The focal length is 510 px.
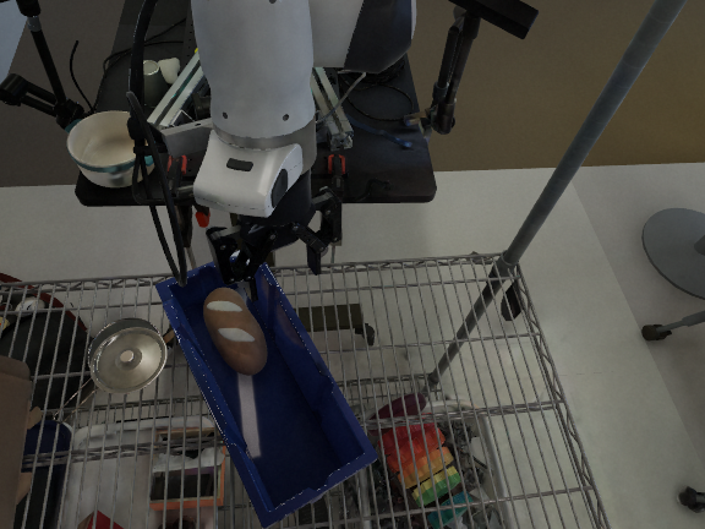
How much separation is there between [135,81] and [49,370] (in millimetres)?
1141

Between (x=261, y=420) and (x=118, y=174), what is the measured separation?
17.49 inches

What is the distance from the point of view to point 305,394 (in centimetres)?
70.0

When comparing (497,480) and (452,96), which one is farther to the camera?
(497,480)

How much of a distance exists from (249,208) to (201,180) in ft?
0.15

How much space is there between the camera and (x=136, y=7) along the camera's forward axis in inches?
43.76

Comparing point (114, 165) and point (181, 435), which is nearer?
point (114, 165)

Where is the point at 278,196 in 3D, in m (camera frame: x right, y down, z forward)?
(-0.061, -0.055, 0.421)

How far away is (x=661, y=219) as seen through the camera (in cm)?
189.6

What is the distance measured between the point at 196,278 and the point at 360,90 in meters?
0.52

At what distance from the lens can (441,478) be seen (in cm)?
101.9

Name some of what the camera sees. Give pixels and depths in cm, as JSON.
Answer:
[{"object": "toy bread", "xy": [246, 349], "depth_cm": 69.1}, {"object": "silver lid", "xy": [113, 364], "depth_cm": 68.9}]

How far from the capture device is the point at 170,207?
38.0cm

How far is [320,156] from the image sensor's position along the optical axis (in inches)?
35.56

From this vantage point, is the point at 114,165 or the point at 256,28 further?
the point at 114,165

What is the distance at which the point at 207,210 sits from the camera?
101.6cm

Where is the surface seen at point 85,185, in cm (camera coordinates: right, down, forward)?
(-43.6, -12.9, 84.3)

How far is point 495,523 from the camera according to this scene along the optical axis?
3.568 ft
